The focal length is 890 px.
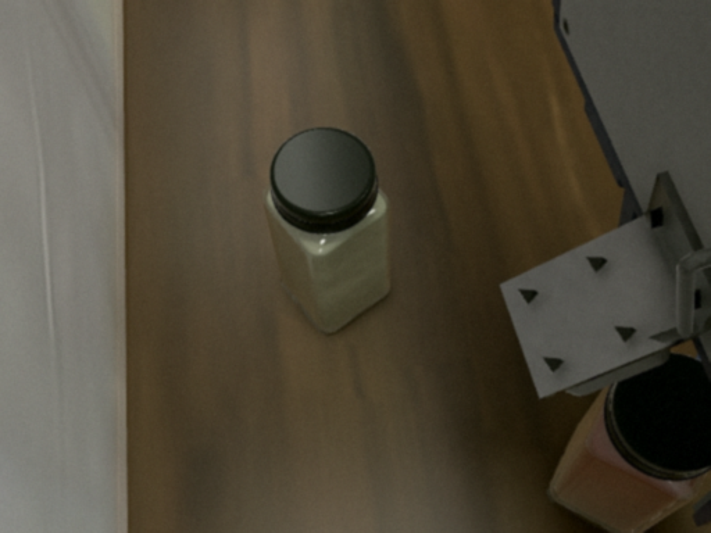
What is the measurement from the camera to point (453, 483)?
1.251ft

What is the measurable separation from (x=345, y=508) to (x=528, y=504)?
0.254ft

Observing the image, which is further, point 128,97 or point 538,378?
point 128,97

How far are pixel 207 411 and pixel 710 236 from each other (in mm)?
283

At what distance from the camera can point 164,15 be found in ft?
1.64

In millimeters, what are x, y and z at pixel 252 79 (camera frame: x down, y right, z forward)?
(-100, -55, 478)

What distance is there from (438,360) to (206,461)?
0.368ft

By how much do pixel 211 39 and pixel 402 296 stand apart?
0.610 feet

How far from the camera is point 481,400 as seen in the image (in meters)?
0.40

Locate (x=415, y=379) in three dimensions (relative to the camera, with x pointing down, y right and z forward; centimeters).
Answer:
(5.1, 2.7, 40.2)

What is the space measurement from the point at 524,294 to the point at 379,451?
213mm

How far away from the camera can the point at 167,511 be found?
1.246 ft

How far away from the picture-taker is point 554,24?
0.22 metres

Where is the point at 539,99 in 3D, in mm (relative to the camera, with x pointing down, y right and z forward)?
(-88, 96, 467)

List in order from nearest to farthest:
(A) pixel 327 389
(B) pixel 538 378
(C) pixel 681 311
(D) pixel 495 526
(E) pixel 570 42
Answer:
1. (C) pixel 681 311
2. (B) pixel 538 378
3. (E) pixel 570 42
4. (D) pixel 495 526
5. (A) pixel 327 389

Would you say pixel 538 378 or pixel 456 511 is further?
pixel 456 511

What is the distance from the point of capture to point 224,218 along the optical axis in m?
0.44

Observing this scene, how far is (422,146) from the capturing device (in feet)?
1.50

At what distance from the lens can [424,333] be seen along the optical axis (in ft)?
1.35

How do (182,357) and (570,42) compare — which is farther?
(182,357)

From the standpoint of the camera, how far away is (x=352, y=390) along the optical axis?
0.40 m

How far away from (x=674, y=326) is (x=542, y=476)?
0.730 ft

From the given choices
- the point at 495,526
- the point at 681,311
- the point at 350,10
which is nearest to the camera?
the point at 681,311
